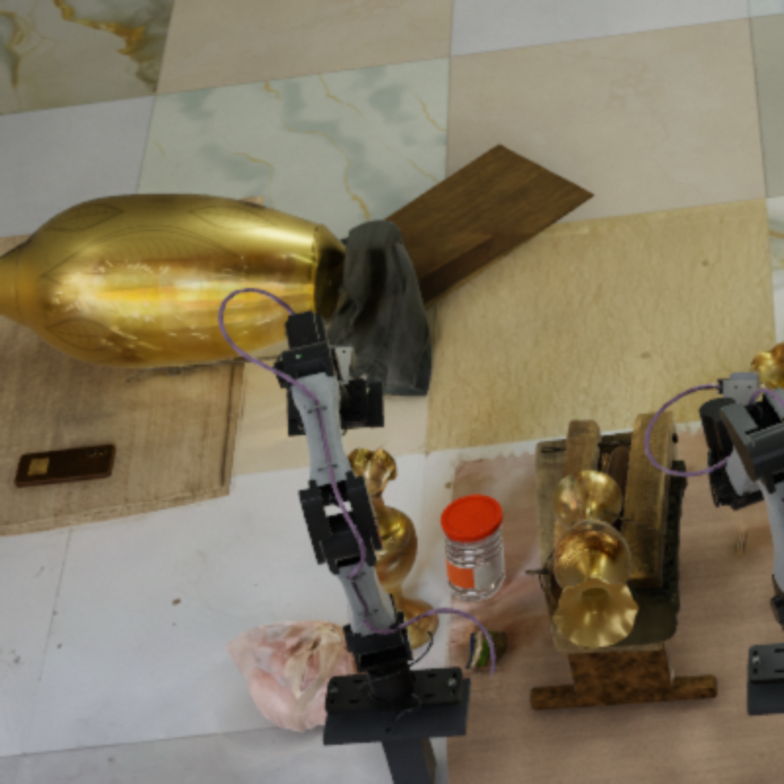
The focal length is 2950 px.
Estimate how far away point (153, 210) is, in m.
5.103
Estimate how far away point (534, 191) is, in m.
5.505
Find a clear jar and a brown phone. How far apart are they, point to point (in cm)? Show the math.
Clear jar: at (469, 569), depth ≈ 463.3 cm
Brown phone: at (102, 455), depth ≈ 508.0 cm
Difference in the image plane ≈ 67.6 cm
Depth difference = 508.0 - 463.3 = 44.7 cm
Total distance = √(difference in the image plane² + depth difference²) = √(67.6² + 44.7²) = 81.0 cm
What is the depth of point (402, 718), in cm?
429.4
